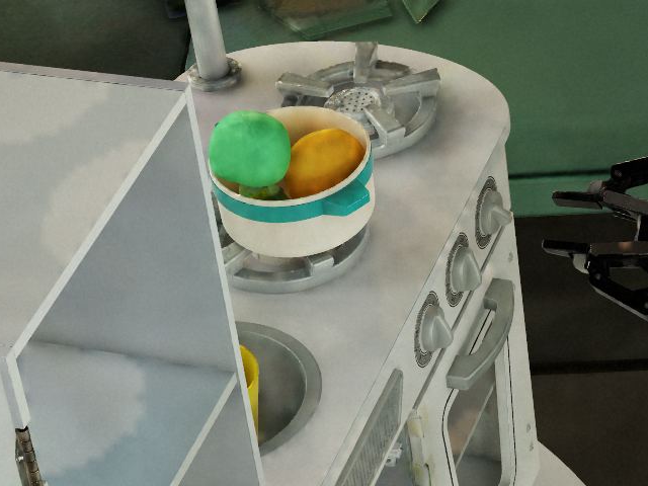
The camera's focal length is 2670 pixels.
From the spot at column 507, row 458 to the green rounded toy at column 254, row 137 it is 1.5 feet.
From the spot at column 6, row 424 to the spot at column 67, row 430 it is 0.9 feet.
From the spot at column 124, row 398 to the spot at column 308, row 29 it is 6.7 feet.
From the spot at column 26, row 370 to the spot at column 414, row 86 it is 1.8 feet.
